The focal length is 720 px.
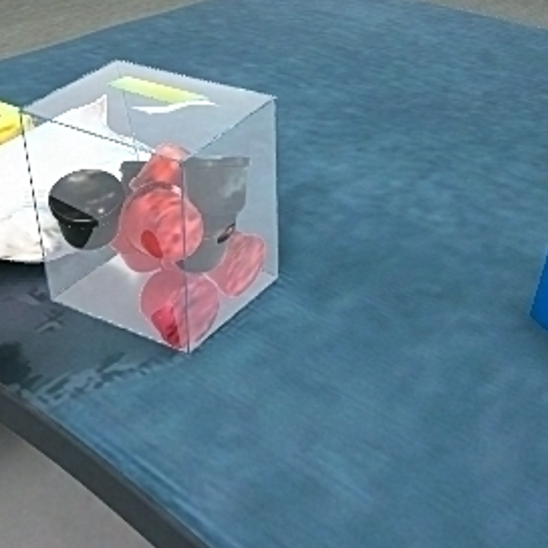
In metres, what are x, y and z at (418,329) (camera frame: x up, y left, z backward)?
(-0.026, -0.072, -0.376)

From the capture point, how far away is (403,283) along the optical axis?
0.41m

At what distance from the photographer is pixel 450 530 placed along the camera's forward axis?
289 millimetres

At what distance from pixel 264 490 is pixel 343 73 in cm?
44.8

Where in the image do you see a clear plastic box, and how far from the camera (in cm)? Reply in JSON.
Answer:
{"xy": [127, 158], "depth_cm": 28.8}

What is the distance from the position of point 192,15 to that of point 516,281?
505mm

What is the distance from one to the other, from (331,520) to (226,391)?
73 millimetres

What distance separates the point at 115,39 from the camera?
0.69 metres

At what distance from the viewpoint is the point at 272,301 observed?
0.39 m

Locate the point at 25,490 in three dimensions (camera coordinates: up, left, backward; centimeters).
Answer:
(-32.4, 38.3, -116.3)

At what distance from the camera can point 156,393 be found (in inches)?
13.00

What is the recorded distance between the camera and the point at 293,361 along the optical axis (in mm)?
352

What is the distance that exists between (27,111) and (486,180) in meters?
0.33

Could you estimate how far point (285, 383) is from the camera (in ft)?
1.12

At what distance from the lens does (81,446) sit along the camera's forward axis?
307mm
